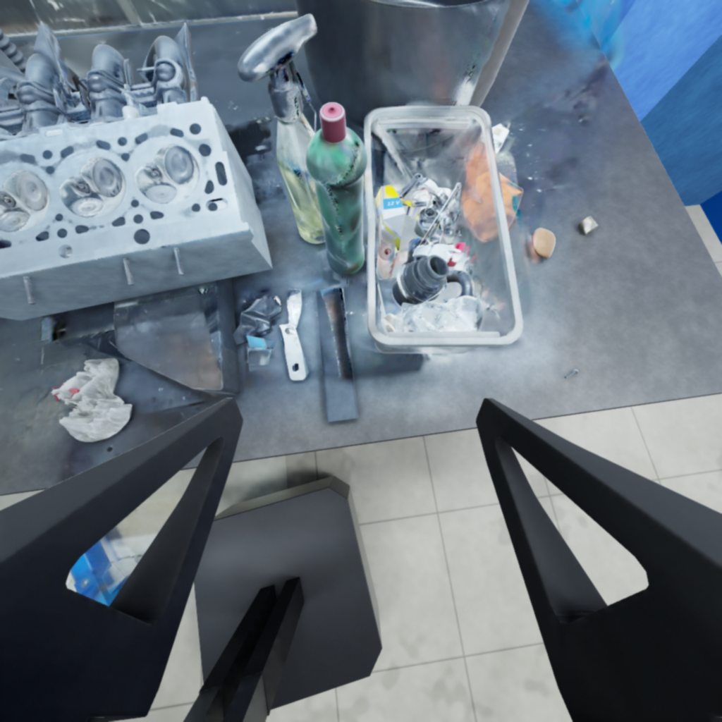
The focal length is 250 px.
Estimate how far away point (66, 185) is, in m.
0.285
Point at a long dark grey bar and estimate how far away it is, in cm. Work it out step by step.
Pixel: (338, 402)
Opposite edges: (327, 289), (342, 420)
Span in pixels = √((342 - 327)² + (420 - 289)²) = 132 px
Real span ≈ 22.7 cm
Depth = focal length × real span / span in pixels = 250 × 22.7 / 132 = 43.0 cm
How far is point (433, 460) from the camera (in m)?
1.222
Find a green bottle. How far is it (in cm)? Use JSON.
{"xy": [326, 164], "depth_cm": 26.9}
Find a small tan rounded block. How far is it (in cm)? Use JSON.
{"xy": [542, 235], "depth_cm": 46.4}
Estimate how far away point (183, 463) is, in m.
0.071
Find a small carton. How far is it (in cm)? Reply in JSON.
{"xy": [388, 218], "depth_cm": 38.8}
